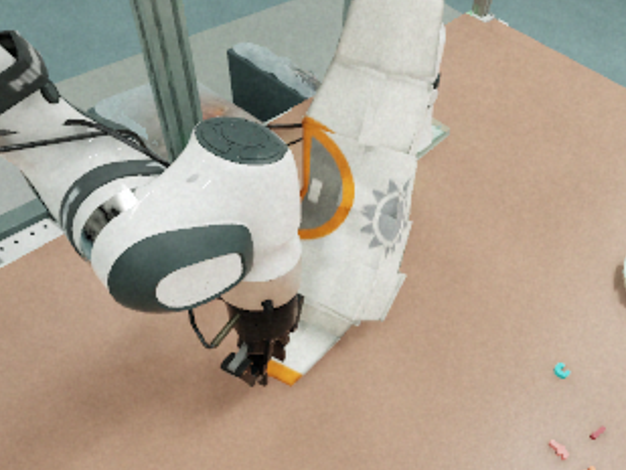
Q: i need the depth for the spot at pixel 27,219
No need to be exact.
A: 146 cm
Q: I'd like to know which is nearer the camera: the spot at pixel 491,92 or the spot at pixel 515,268.
A: the spot at pixel 515,268
Q: What distance separates the spot at pixel 132,205 from the camera? No need to be exact.
A: 45 cm
Q: How far is the spot at pixel 84,191 from where the picture was taken? No need to be exact.
A: 47 cm
Q: Give an estimate of the distance between the spot at pixel 473,329 and the spot at pixel 132,205. No need to be exact.
A: 54 cm
Q: Can you measure the spot at pixel 515,268 to the spot at pixel 27,219? No need to be exact.
A: 114 cm
Q: How much distance separates the camera from the spot at pixel 416,392? No need to be exact.
A: 72 cm
Q: what depth is the spot at pixel 473,329 at
No need to be exact.
A: 79 cm
